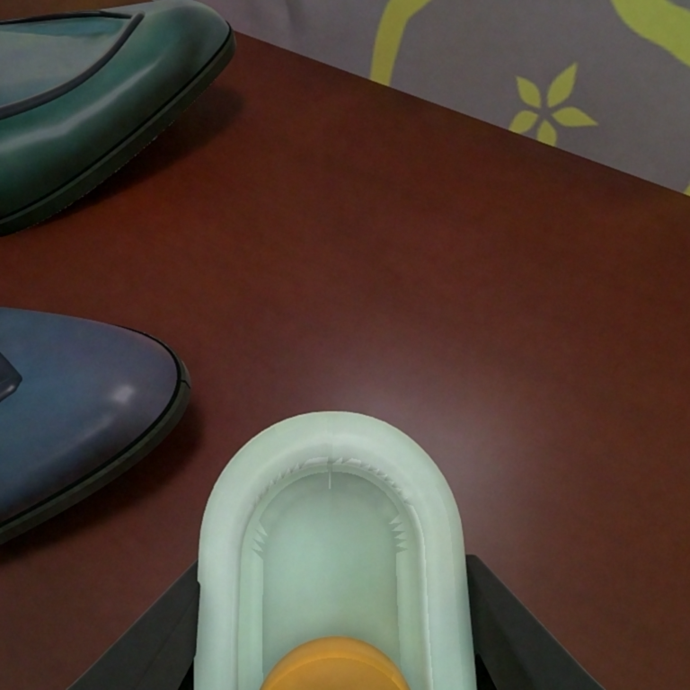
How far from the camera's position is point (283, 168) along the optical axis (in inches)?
10.05

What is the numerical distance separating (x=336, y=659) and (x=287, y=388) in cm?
12.5

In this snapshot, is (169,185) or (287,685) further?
(169,185)

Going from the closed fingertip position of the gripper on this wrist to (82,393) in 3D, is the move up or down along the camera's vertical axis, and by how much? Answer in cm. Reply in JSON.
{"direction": "up", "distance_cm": 3.0}

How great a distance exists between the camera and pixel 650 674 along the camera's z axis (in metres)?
0.147

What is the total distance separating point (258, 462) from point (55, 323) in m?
0.107

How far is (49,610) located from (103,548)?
2.2 cm

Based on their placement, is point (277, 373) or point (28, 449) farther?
point (277, 373)

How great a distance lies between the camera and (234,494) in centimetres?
7.9

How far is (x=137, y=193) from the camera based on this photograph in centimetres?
24.5

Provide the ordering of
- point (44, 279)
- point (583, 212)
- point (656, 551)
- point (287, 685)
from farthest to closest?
point (583, 212) → point (44, 279) → point (656, 551) → point (287, 685)

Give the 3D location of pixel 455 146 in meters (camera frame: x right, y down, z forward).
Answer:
(0.059, -0.105, 0.265)

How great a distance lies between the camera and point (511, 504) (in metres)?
0.171

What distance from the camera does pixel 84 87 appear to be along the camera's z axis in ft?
0.709

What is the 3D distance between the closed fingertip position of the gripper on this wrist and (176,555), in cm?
9.3

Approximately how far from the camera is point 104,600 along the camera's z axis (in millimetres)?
156

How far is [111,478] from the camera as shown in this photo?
147mm

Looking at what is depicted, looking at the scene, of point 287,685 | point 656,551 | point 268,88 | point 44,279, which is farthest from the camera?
point 268,88

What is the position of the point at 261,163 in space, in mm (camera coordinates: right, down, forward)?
(-43, -93, 257)

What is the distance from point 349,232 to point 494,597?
0.608 ft

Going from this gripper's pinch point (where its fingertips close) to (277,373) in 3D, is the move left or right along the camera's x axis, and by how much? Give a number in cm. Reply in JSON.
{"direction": "left", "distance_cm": 2.6}

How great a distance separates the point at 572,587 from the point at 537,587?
1.1cm

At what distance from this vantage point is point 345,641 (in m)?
0.079

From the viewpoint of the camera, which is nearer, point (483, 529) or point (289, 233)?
point (483, 529)

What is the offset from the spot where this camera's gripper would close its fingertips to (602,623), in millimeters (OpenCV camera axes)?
(80, 43, 62)

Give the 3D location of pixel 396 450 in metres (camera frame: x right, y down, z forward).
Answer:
(0.009, 0.018, 0.083)

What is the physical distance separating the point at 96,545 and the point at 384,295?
0.142 meters
